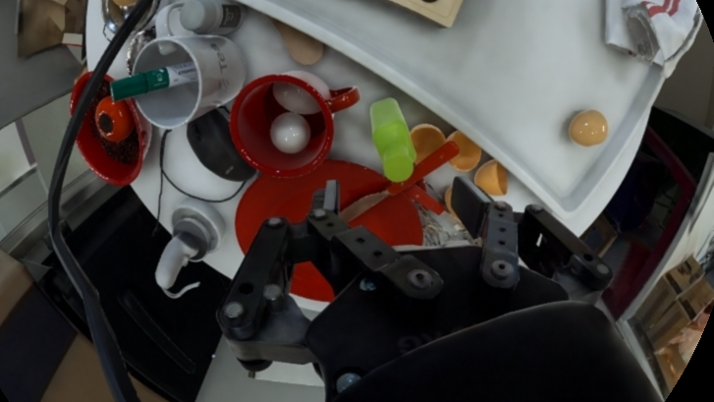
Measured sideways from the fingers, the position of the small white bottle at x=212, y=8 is 14.7 centimeters left.
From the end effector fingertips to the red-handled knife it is 12.0 centimeters.
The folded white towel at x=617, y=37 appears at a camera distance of 17.9 centimeters.
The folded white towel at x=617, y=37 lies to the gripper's right.
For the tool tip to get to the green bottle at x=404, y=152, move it 1.2 centimeters right, 1.2 centimeters up and 3.2 centimeters forward.
